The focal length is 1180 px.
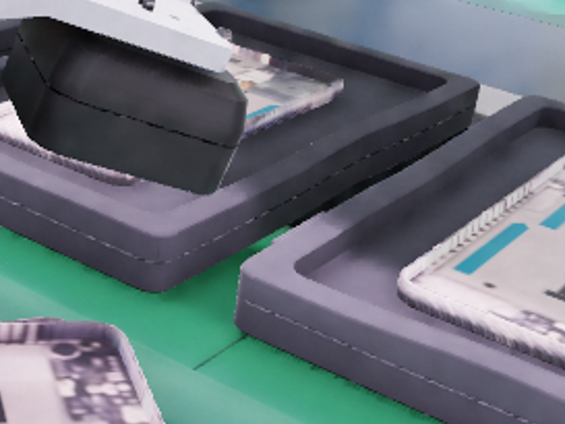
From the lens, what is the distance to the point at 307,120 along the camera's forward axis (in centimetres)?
51.5

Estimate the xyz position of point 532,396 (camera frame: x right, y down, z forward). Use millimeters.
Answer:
(66, 49, 319)

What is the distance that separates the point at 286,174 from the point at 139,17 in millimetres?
222

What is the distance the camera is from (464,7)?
0.80m

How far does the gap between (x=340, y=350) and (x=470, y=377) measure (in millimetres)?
40

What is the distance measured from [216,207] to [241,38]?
240mm

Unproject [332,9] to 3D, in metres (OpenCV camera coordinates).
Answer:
(0.031, -0.127, 0.749)

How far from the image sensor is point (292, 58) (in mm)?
597

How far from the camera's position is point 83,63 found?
214 millimetres

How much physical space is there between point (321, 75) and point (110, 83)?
346 mm

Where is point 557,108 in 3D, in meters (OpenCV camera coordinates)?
(0.123, -0.046, 0.546)

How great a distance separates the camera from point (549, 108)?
0.55 m

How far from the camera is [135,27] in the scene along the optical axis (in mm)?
212

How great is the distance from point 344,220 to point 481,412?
0.09 metres

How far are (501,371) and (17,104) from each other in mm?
158

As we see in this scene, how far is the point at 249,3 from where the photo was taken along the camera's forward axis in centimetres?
73.7

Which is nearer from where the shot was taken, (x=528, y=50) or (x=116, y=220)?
(x=116, y=220)

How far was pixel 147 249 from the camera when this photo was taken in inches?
14.66

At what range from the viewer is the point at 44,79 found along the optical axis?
0.719 ft
